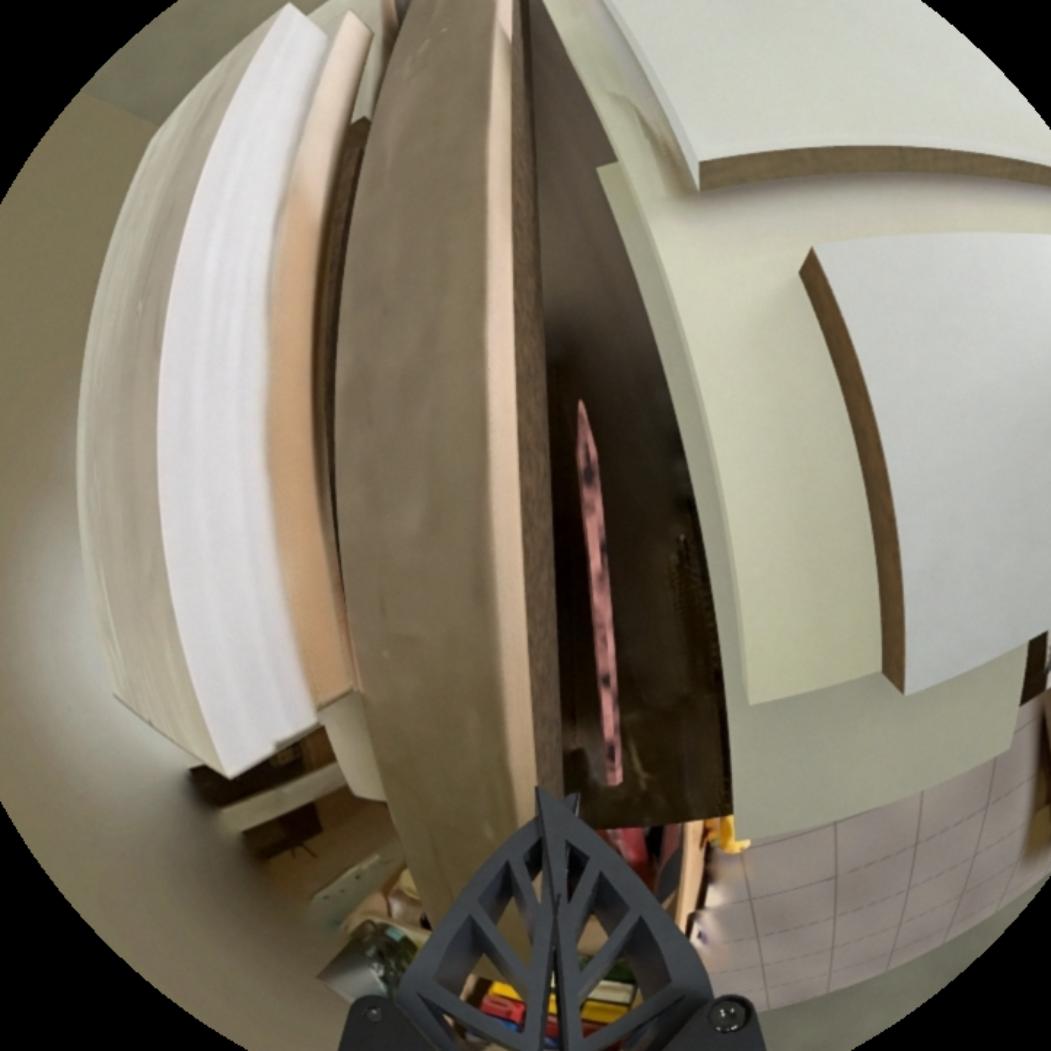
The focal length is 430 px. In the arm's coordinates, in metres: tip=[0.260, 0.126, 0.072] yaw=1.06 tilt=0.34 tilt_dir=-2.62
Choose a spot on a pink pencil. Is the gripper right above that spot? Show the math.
Pink pencil: pixel (592, 513)
Where the gripper would land: (604, 693)
Error right in the image ≈ -0.006 m
Error up in the image ≈ 0.066 m
Image right, in the arm's axes = (cos(yaw), sin(yaw)) = (cos(1.06), sin(1.06)) = (0.489, 0.872)
Image up, in the arm's axes = (-sin(yaw), cos(yaw)) = (-0.872, 0.489)
Move = error right × image right + error up × image up = -0.006 × (0.489, 0.872) + 0.066 × (-0.872, 0.489) = (-0.060, 0.027) m
Goal = tip + move = (0.260, 0.126) + (-0.060, 0.027) = (0.200, 0.153) m
Distance to move = √((-0.060)² + 0.027²) = 0.066 m
Lined up (within 0.02 m)? 0.066 ≥ 0.02, so no
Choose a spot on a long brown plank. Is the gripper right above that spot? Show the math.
Long brown plank: pixel (454, 499)
Where the gripper would land: (604, 693)
Error right in the image ≈ -0.033 m
Error up in the image ≈ 0.072 m
Image right, in the arm's axes = (cos(yaw), sin(yaw)) = (cos(1.06), sin(1.06)) = (0.489, 0.872)
Image up, in the arm's axes = (-sin(yaw), cos(yaw)) = (-0.872, 0.489)
Move = error right × image right + error up × image up = -0.033 × (0.489, 0.872) + 0.072 × (-0.872, 0.489) = (-0.079, 0.006) m
Goal = tip + move = (0.260, 0.126) + (-0.079, 0.006) = (0.181, 0.132) m
Distance to move = √((-0.079)² + 0.006²) = 0.079 m
Lined up (within 0.02 m)? 0.079 ≥ 0.02, so no
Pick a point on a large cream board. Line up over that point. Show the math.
Large cream board: pixel (799, 551)
Where the gripper would land: (604, 693)
Error right in the image ≈ 0.057 m
Error up in the image ≈ 0.058 m
Image right, in the arm's axes = (cos(yaw), sin(yaw)) = (cos(1.06), sin(1.06)) = (0.489, 0.872)
Image up, in the arm's axes = (-sin(yaw), cos(yaw)) = (-0.872, 0.489)
Move = error right × image right + error up × image up = 0.057 × (0.489, 0.872) + 0.058 × (-0.872, 0.489) = (-0.023, 0.078) m
Goal = tip + move = (0.260, 0.126) + (-0.023, 0.078) = (0.237, 0.204) m
Distance to move = √((-0.023)² + 0.078²) = 0.081 m
Lined up already (within 0.02 m)? 0.081 ≥ 0.02, so no
